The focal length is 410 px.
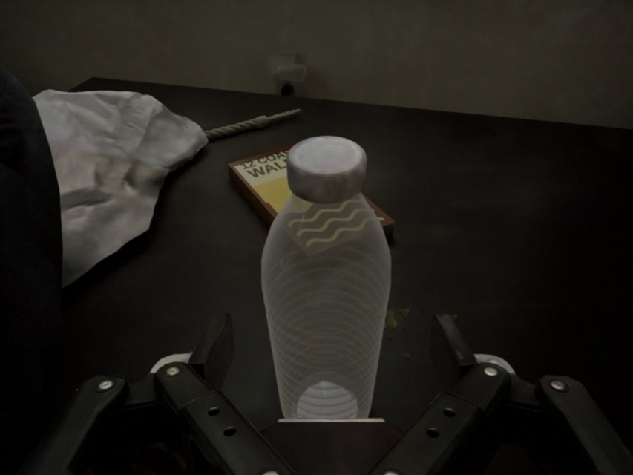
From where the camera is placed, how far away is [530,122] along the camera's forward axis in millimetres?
595

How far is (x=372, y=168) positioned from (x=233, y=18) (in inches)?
27.90

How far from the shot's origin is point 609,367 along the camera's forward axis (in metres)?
0.297

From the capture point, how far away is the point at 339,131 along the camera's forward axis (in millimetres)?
582

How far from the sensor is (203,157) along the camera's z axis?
1.756 feet

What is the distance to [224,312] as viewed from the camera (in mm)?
346

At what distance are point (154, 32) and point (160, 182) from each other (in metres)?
0.800

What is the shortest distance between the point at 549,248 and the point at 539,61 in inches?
28.15

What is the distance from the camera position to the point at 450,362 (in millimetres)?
147

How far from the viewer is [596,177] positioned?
0.485 meters

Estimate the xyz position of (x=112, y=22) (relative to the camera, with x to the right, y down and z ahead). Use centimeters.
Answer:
(-52.1, -55.0, 106.1)

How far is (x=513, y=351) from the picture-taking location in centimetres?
31.0

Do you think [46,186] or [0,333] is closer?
[46,186]

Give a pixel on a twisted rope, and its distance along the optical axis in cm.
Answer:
(222,131), 56.9 cm

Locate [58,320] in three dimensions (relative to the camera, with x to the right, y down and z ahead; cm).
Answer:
(-18.4, 5.9, 29.8)

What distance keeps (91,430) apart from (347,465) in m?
0.068

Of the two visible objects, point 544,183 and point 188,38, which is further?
point 188,38

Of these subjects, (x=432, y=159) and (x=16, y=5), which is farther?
(x=16, y=5)
